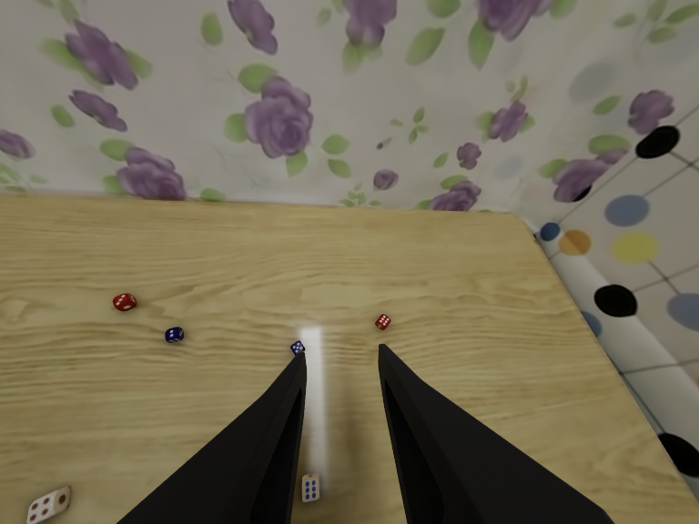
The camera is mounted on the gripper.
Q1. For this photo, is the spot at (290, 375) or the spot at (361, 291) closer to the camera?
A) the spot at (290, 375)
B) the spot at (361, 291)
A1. A)

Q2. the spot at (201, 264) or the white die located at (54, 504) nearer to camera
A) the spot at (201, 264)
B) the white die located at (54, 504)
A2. B)

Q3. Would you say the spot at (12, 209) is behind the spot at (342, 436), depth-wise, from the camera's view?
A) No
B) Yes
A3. B)

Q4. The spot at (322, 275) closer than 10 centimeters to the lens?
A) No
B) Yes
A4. A)

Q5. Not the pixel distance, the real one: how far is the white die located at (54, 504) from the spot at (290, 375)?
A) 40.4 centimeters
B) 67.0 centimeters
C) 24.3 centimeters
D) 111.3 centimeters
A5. C)

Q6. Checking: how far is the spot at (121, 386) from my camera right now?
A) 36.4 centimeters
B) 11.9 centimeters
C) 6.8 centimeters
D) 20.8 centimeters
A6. D)

